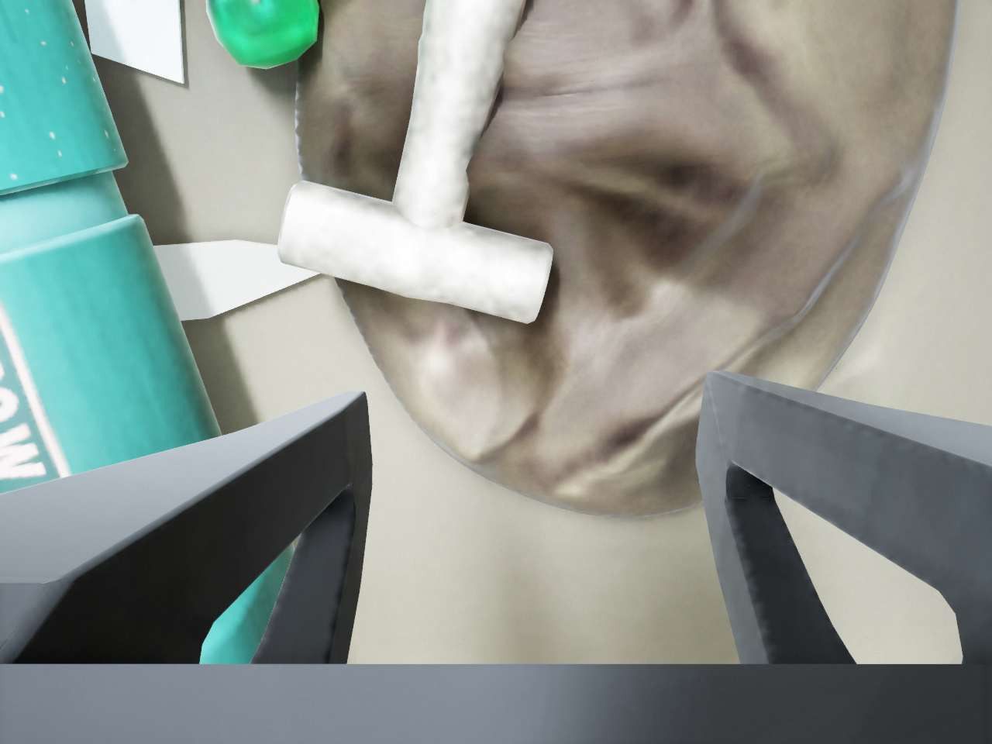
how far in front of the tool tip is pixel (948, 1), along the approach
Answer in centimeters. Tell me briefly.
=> About 12.5 cm, forward only.
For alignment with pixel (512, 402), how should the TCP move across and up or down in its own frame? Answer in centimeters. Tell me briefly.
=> It's 0.1 cm left and 5.0 cm down.
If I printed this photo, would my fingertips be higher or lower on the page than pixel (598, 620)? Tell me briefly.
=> In the photo, the fingertips appear higher than pixel (598, 620).
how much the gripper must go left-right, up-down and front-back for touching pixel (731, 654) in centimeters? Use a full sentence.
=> Move the gripper 7.3 cm right, 15.1 cm down and 10.5 cm forward.
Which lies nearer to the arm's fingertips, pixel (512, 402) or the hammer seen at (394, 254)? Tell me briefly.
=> It's the hammer seen at (394, 254) that's closer.
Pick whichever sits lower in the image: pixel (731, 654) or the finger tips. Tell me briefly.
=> Pixel (731, 654) is lower in the image.
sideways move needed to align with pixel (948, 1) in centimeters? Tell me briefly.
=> That's 10.6 cm right.
